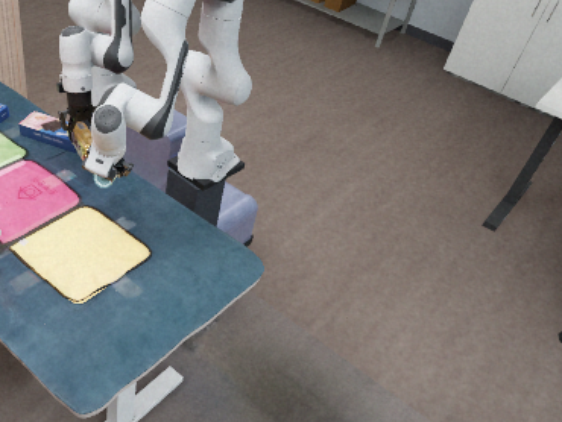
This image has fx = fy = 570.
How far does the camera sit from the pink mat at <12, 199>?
161 cm.
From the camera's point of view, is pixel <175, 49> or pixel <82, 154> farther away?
Pixel <82, 154>.
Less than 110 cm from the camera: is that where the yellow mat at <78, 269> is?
No.
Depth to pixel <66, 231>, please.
157 cm.
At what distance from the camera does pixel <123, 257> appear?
154 cm.
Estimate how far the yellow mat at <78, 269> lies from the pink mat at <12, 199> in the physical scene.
35 cm.
